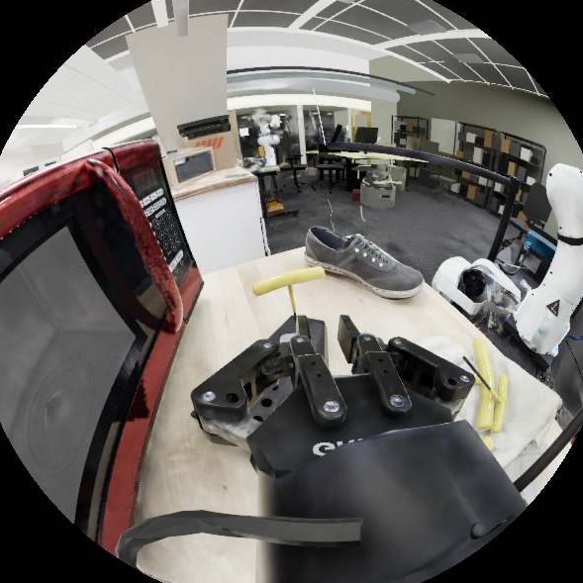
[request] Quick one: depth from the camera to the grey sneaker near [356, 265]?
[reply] About 35.7 centimetres.
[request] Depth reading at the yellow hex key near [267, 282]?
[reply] About 22.3 centimetres.
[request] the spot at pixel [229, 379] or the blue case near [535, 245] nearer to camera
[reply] The spot at pixel [229, 379].
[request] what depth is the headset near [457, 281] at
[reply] About 42.6 centimetres.
